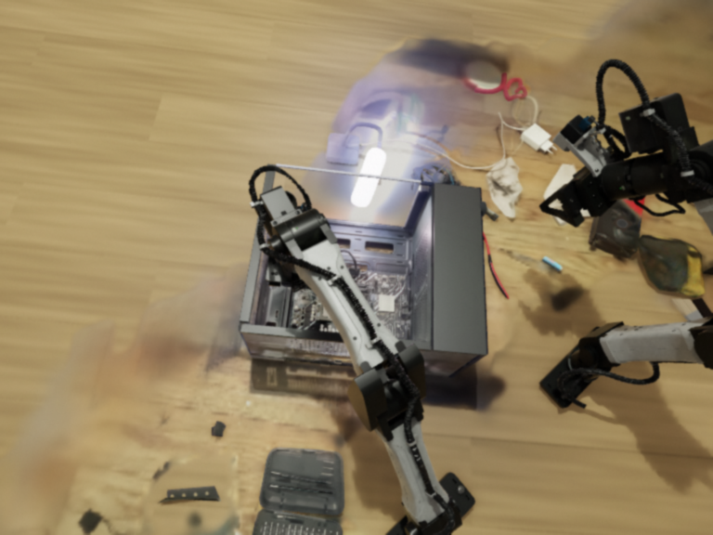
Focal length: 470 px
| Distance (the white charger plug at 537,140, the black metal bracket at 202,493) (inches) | 44 |
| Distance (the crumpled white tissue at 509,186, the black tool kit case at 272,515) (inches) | 36 |
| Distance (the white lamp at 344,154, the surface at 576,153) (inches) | 23 |
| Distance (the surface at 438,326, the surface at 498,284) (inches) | 13 |
